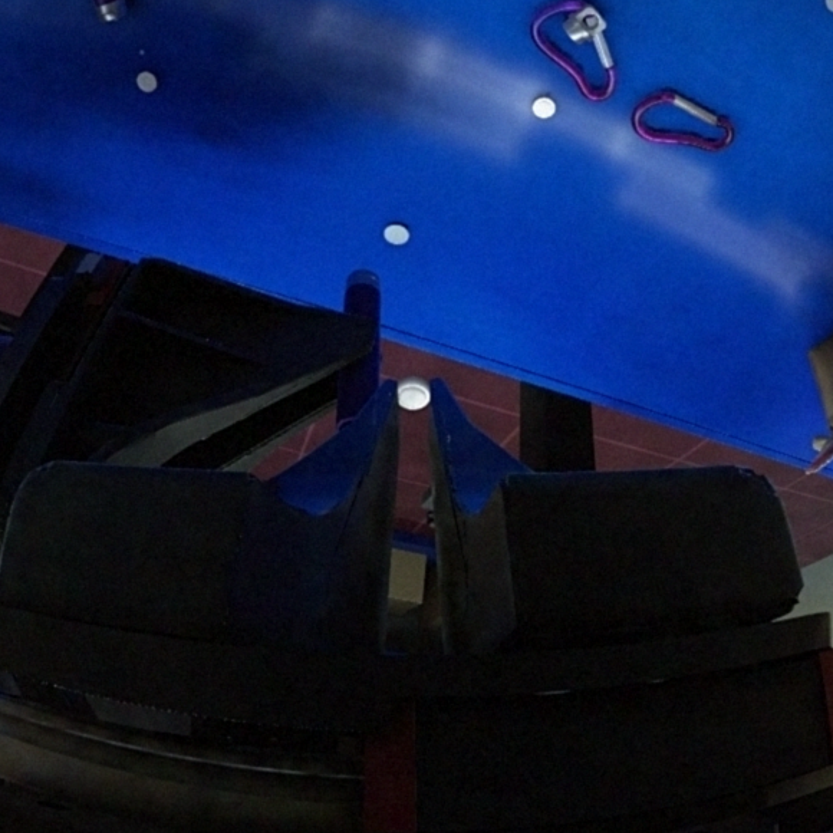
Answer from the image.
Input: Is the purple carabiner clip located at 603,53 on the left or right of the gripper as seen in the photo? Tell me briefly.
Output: Going by the photo, right.
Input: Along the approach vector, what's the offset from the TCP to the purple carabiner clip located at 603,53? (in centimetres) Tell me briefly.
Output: 12.5 cm in the pointing direction.
